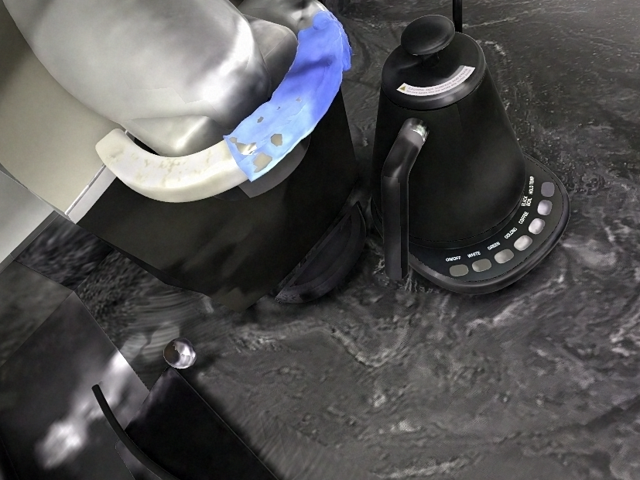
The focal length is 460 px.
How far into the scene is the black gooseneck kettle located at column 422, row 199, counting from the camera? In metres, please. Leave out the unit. 0.396
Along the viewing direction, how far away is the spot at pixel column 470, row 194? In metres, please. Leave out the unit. 0.386
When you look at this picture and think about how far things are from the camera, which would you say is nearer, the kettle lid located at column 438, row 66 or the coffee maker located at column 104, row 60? coffee maker
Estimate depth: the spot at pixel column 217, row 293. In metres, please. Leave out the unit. 0.455
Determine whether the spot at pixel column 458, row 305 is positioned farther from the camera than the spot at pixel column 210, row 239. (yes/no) yes
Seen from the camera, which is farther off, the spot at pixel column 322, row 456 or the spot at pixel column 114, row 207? spot at pixel column 322, row 456
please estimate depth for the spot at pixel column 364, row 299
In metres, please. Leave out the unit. 0.478
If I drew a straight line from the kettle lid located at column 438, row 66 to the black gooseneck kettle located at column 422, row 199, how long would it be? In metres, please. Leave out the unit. 0.111
